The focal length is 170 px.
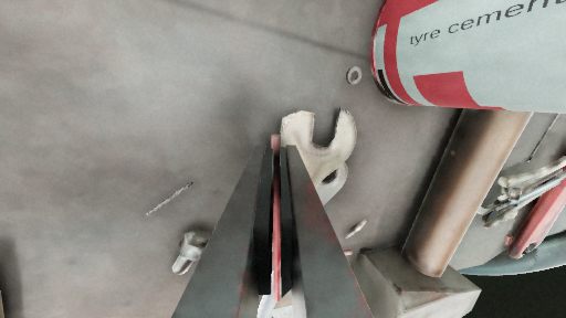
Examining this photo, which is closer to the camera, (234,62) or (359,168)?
(234,62)

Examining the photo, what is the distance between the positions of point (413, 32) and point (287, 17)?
56 millimetres

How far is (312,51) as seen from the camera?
9.1 centimetres

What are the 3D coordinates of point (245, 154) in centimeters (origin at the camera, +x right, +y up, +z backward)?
(-2.1, 0.3, -10.0)

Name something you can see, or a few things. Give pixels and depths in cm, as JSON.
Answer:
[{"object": "short silver bolt", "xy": [190, 250], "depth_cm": 9.5}]

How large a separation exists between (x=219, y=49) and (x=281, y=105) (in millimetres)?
39

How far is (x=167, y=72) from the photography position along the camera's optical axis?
0.254 feet

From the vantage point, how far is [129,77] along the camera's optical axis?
7.5cm

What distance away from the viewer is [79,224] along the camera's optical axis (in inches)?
3.48

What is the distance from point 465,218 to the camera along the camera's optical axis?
0.416 ft

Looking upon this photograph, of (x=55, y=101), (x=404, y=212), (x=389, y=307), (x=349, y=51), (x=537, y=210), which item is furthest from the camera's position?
(x=537, y=210)

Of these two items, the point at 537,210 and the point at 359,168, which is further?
the point at 537,210

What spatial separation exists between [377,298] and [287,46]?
18.5 centimetres

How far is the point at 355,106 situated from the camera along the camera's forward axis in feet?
0.356

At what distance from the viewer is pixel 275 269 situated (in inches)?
3.58

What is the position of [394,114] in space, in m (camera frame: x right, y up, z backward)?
(0.076, 0.030, -0.119)

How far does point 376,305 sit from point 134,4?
0.227 metres

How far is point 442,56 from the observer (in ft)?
0.224
